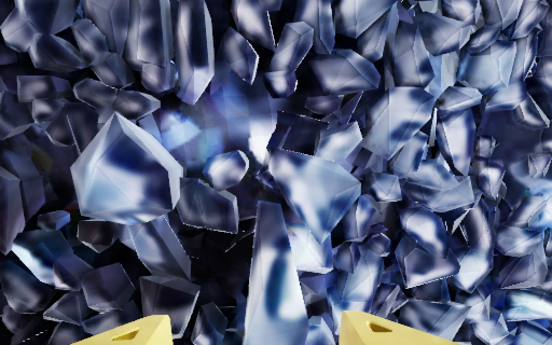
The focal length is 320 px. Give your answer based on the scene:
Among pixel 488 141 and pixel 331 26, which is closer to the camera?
pixel 331 26

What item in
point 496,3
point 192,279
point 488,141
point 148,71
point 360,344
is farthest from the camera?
point 488,141

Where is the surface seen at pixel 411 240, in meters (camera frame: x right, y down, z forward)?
(0.066, 0.033, 0.154)

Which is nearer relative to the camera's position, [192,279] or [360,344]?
[360,344]

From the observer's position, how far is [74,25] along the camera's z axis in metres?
0.10

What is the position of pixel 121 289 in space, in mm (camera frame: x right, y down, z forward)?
(-55, 42, 112)

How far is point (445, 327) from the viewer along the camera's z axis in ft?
0.53

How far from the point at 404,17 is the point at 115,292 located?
15.0 centimetres

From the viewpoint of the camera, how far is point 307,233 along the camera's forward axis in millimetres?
107

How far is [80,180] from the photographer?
0.292 feet

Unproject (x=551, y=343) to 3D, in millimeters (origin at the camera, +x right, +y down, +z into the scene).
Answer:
(166, 103, 191)

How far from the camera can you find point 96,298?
0.11 m

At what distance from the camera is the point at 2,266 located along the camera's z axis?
0.12m

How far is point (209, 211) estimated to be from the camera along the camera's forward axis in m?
0.10

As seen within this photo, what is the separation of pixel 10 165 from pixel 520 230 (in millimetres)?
247

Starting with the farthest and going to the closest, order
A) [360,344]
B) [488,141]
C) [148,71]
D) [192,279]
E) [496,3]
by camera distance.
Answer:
[488,141], [496,3], [192,279], [148,71], [360,344]

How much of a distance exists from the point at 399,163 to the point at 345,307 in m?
0.07

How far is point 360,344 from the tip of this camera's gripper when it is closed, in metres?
0.03

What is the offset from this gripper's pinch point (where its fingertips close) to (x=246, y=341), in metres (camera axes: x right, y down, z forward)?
(-0.004, 0.013, 0.016)

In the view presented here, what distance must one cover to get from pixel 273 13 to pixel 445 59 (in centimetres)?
9.8

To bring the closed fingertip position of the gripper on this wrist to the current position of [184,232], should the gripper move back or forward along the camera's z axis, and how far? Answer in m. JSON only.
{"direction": "forward", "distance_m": 0.027}

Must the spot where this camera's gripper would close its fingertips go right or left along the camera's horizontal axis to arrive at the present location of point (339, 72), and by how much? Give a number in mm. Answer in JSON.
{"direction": "right", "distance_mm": 26}

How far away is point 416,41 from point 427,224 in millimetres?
82

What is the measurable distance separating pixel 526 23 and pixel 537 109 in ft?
0.17

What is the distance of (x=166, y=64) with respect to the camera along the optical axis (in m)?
0.10

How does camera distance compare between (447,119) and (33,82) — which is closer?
(33,82)

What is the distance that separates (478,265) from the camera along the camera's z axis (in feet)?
0.56
